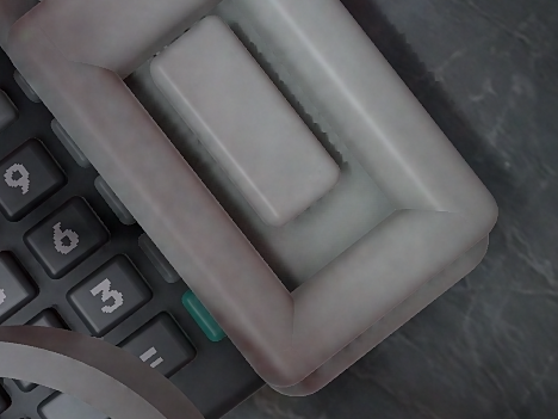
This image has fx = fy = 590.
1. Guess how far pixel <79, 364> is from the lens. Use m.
0.080 metres
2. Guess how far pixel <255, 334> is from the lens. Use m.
0.110 metres
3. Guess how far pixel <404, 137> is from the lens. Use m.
0.115 metres
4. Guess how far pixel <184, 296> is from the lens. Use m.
0.137 metres
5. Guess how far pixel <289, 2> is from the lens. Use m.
0.113 metres
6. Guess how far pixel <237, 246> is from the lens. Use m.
0.112 metres
